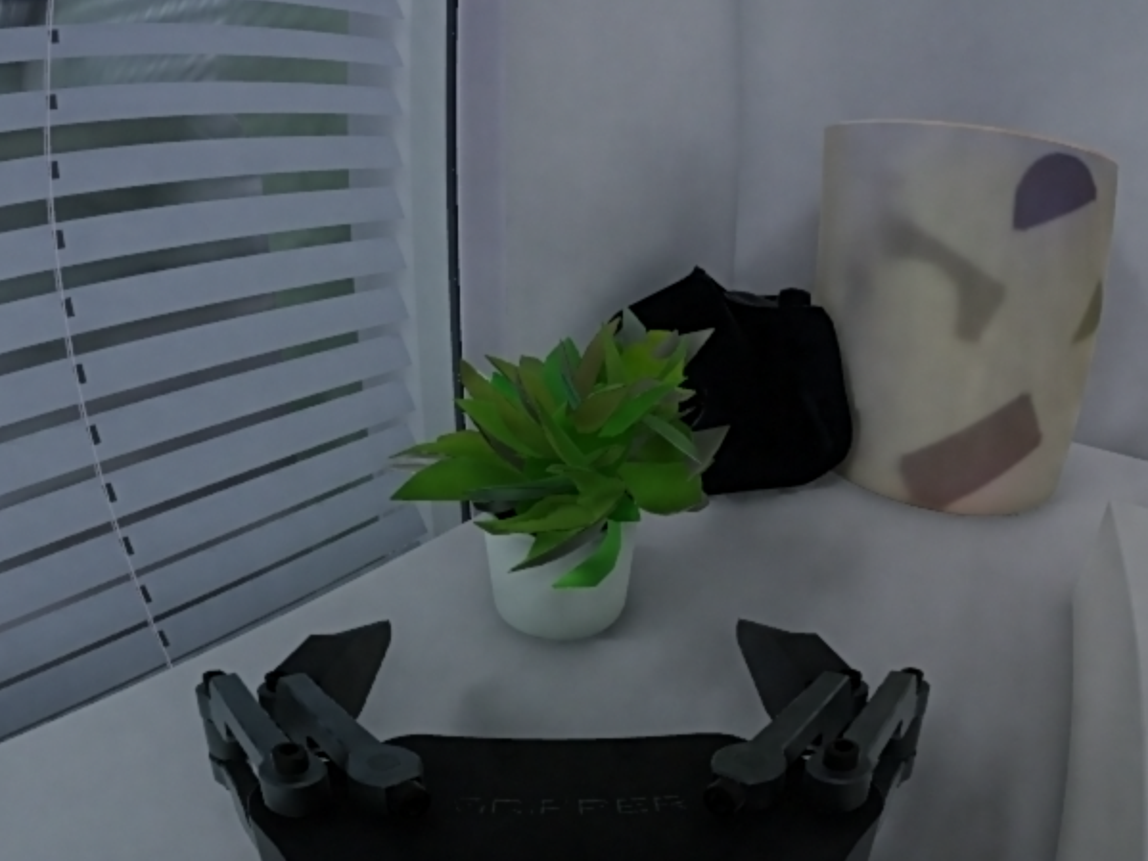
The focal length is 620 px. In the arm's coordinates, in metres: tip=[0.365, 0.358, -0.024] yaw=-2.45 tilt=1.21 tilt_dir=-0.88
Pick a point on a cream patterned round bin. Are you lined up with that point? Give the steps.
Cream patterned round bin: pixel (966, 302)
Where the gripper would land, going straight down: (561, 668)
Gap right in the image ~ 0.186 m
Gap up in the image ~ 0.089 m
Image right, in the arm's axes = (cos(yaw), sin(yaw)) = (cos(-2.45), sin(-2.45)) = (-0.770, -0.638)
Image up, in the arm's axes = (-sin(yaw), cos(yaw)) = (0.638, -0.770)
Move = gap right * image right + gap up * image up = 0.186 * (-0.770, -0.638) + 0.089 * (0.638, -0.770) = (-0.086, -0.187) m
Goal = tip + move = (0.365, 0.358) + (-0.086, -0.187) = (0.279, 0.171) m
Length of the move = sqrt((-0.086)**2 + (-0.187)**2) = 0.206 m
Lined up (within 0.02 m)? 0.206 >= 0.02, so no
